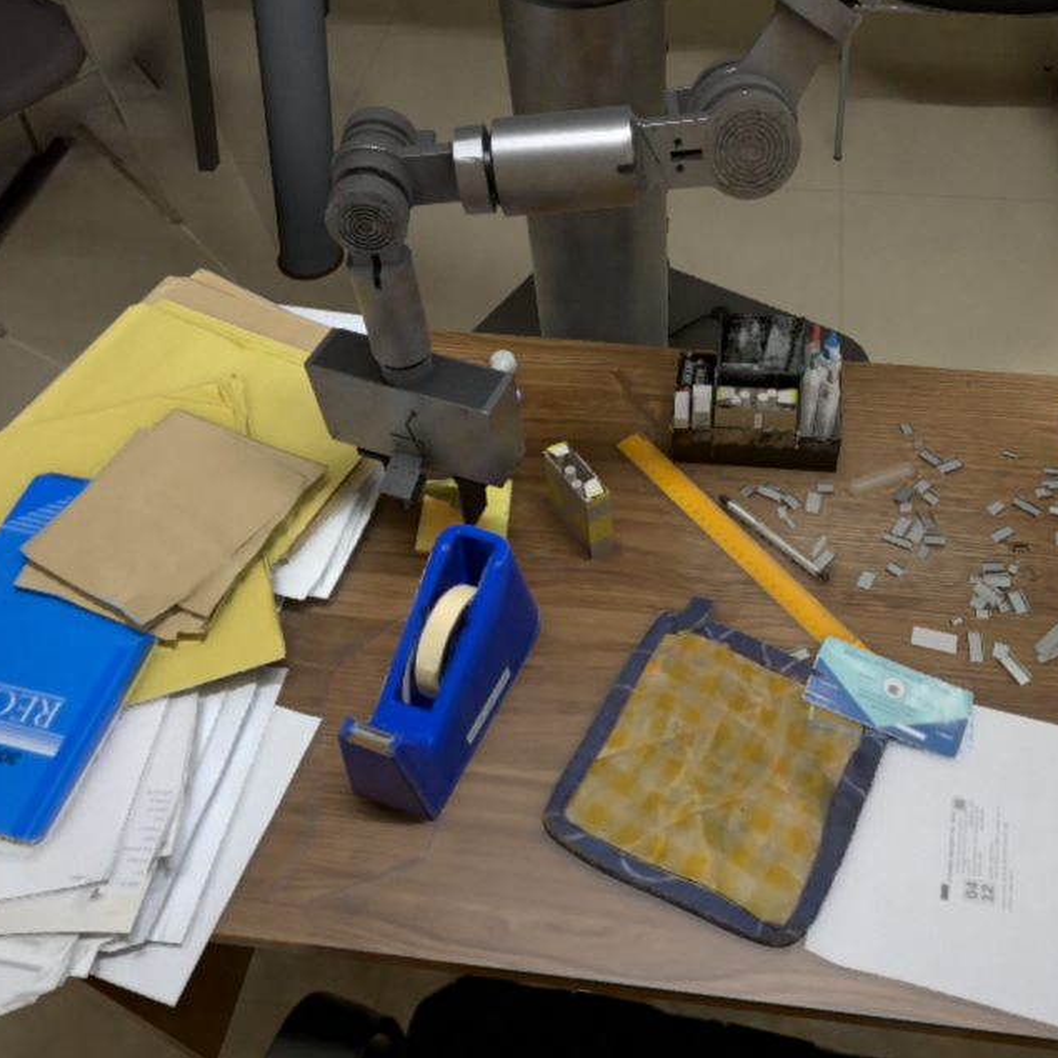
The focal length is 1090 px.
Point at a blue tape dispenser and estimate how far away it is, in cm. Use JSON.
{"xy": [405, 772], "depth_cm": 73.5}
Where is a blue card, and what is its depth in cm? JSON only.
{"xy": [937, 717], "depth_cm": 82.6}
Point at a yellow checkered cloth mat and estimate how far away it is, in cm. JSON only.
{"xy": [668, 753], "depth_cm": 80.5}
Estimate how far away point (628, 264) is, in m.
1.186
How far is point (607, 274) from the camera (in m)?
1.187
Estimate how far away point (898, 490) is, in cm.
95.8
